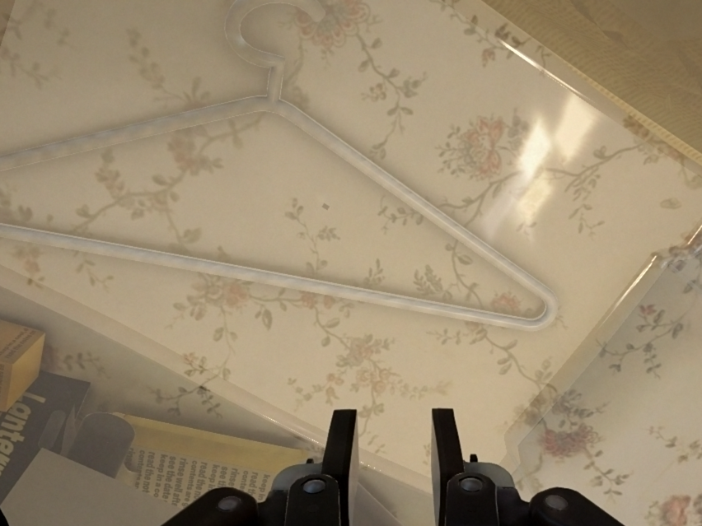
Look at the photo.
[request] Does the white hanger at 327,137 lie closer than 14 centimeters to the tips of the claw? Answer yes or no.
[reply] no
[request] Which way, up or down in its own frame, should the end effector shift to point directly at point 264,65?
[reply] up
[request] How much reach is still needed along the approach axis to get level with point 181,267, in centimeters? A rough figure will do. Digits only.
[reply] 23
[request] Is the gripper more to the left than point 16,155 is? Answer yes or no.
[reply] no
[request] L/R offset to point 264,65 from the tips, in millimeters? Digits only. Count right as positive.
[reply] -73
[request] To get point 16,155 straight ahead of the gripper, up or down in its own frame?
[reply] up
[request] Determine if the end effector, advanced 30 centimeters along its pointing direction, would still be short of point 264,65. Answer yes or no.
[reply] no
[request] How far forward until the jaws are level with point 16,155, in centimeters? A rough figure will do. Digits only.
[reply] 22
